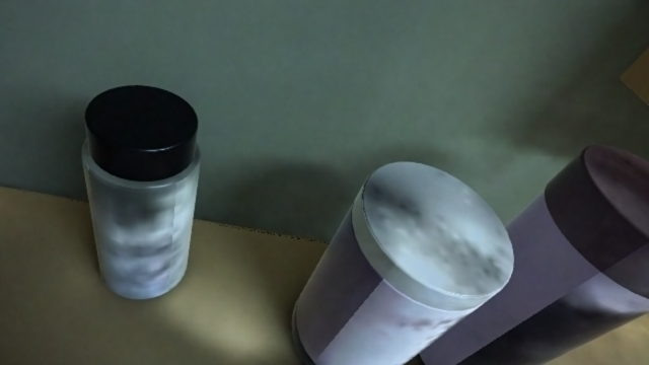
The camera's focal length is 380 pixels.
Q1. Find the distance between the surface at <641, 200> and the camera.
a. 0.39 m
b. 0.18 m
A1. b.

Q2. How far from the camera would you say the surface at <401, 331> is?
a. 0.19 m
b. 0.13 m
A2. a.

Q3. Find out if the cylindrical canister located at <395, 238> is farther than 0.29 m from the camera
a. Yes
b. No
A3. b.

Q4. How much distance separates the camera from the jar located at <139, 152>?
a. 0.16 m
b. 0.10 m
A4. a.

Q5. Is the distance from the camera to the surface at <170, 216> smaller than the distance from the camera to the surface at <409, 242>?
a. No
b. Yes
A5. a.

Q6. Guess how far the surface at <119, 252> is from the lens.
a. 0.21 m
b. 0.07 m
c. 0.12 m
d. 0.04 m
A6. a.

Q7. Tell me how far into the scene the surface at <574, 245> sits, measured from the camera.
a. 0.66 m
b. 0.09 m
c. 0.34 m
d. 0.18 m
A7. d.

